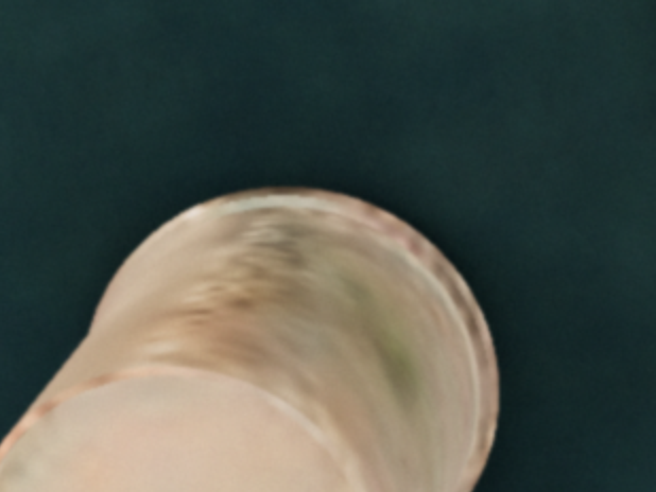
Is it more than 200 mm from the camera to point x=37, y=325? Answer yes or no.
yes
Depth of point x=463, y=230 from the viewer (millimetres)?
289 mm
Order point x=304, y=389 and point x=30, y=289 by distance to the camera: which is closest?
point x=304, y=389
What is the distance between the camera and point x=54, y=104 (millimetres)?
293 mm
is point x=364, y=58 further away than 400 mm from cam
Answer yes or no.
no
